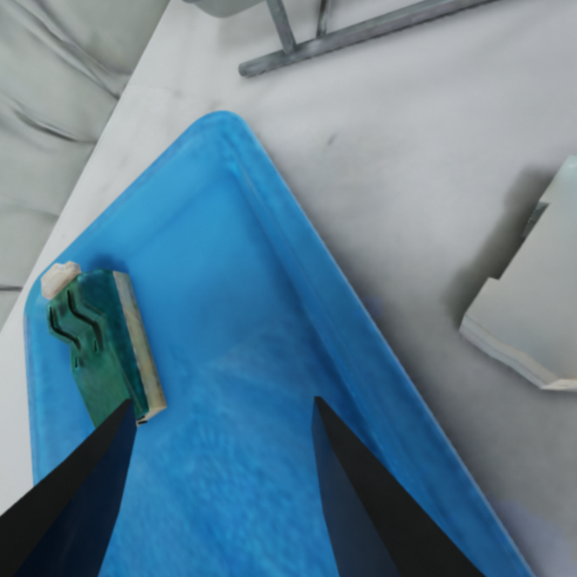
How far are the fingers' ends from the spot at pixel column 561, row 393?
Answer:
It measures 13.4 cm.
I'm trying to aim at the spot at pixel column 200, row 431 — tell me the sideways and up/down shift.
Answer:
Needs 2.1 cm left and 11.1 cm down to point at the spot at pixel column 200, row 431.
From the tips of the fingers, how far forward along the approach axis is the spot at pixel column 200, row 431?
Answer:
Approx. 9.3 cm.
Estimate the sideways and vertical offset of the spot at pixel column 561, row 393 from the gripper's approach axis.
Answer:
Aligning the claw with the spot at pixel column 561, row 393 in the tool frame takes 12.4 cm right and 3.1 cm down.
